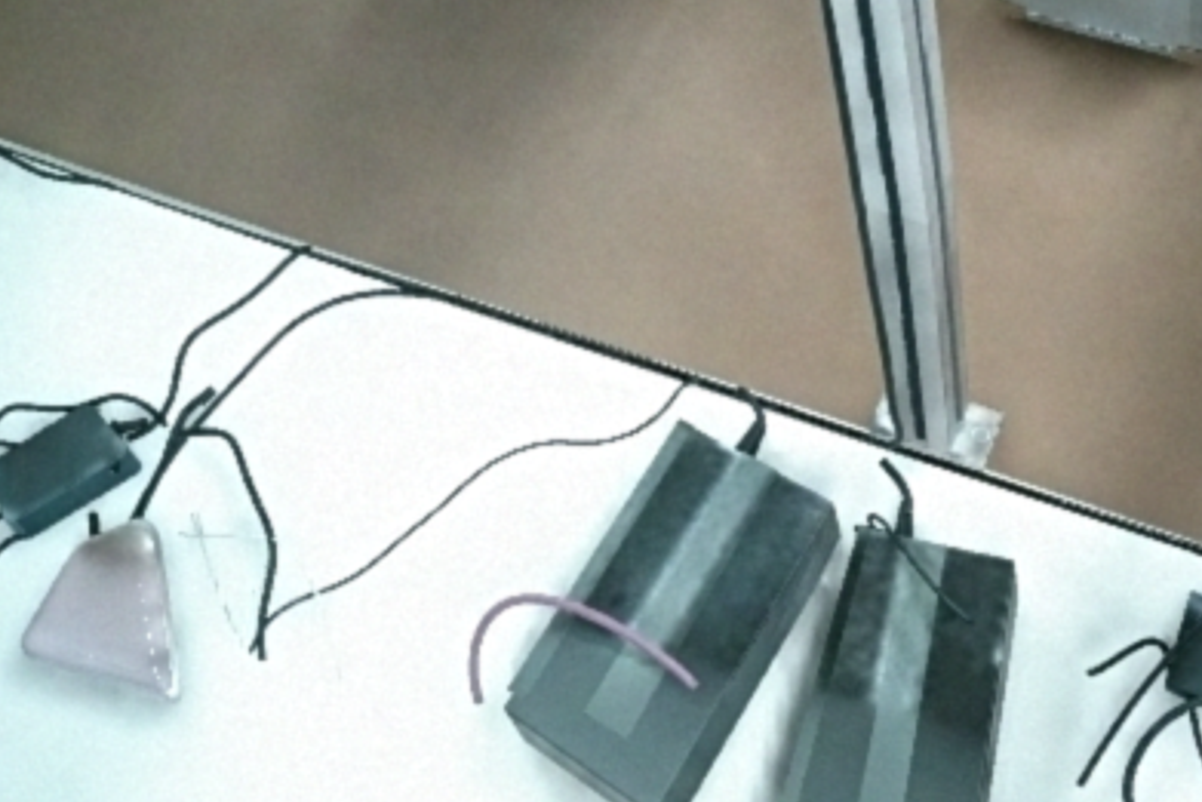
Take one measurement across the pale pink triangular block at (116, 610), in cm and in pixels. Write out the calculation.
True size ~ 11.4 cm
Opposite edges: (97, 678), (144, 519)
Apparent size = sqrt((144 - 97)**2 + (678 - 519)**2) = 166 px
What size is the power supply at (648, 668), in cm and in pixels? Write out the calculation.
True size ~ 23.4 cm
Opposite edges: (578, 779), (774, 470)
Apparent size = sqrt((774 - 578)**2 + (779 - 470)**2) = 366 px
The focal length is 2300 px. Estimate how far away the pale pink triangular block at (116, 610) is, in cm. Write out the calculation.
Depth = focal length * true size / apparent size = 2300 * 11.4 / 166 = 158.0 cm
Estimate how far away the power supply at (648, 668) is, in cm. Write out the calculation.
Depth = focal length * true size / apparent size = 2300 * 23.4 / 366 = 147.0 cm
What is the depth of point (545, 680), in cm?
144.6
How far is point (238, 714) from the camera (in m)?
1.53
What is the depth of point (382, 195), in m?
1.73
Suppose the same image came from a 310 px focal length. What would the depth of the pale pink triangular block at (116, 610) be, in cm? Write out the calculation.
Depth = focal length * true size / apparent size = 310 * 11.4 / 166 = 21.3 cm
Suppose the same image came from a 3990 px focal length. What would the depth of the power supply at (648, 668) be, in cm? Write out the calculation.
Depth = focal length * true size / apparent size = 3990 * 23.4 / 366 = 255.1 cm
